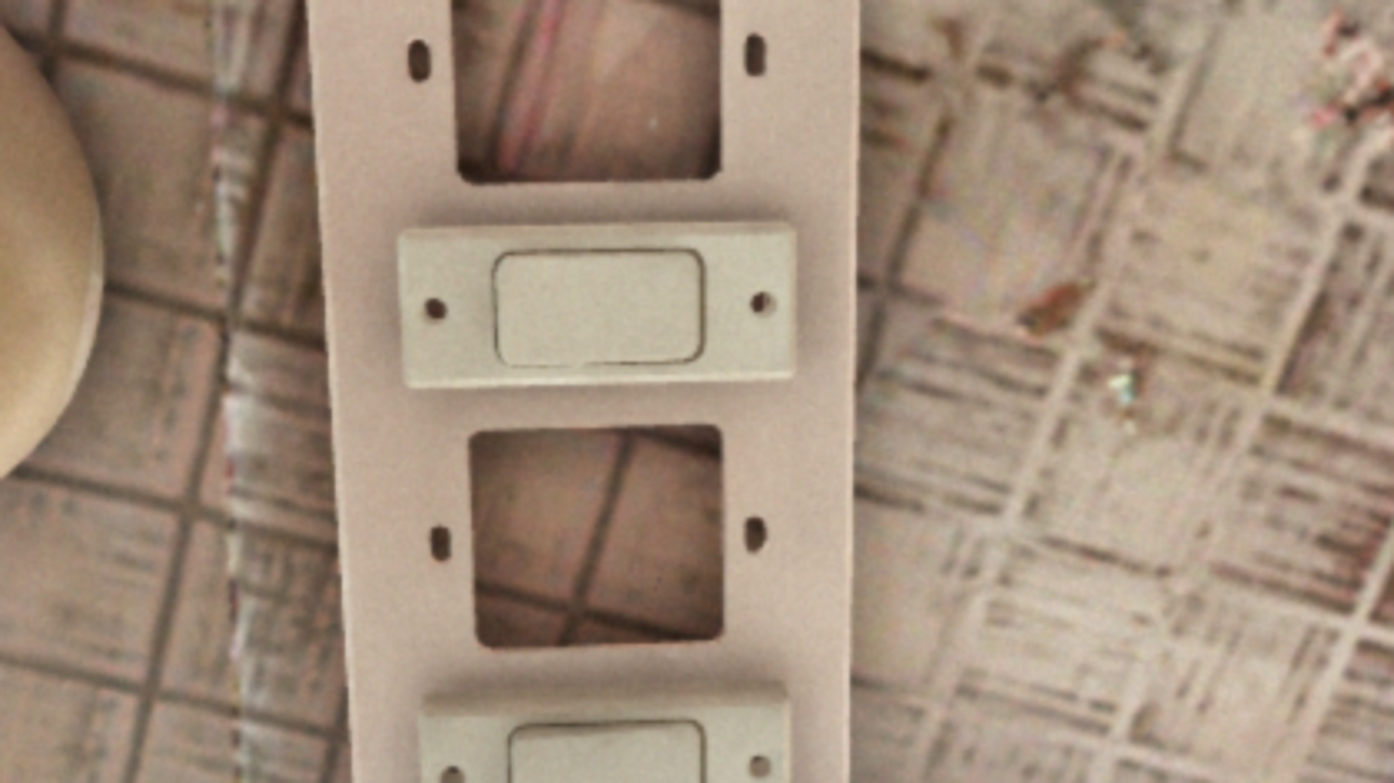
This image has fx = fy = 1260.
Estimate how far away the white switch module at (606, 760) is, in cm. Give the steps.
True size ≈ 5.6 cm
Edge pixels: (422, 767), (789, 754)
Size in pixels = √((789 - 422)² + (767 - 754)²) = 367 px
Depth = focal length · true size / size in pixels = 1260 · 5.6 / 367 = 19.2 cm
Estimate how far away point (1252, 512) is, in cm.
21.7
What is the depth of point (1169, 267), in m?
0.205
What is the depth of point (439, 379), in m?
0.180
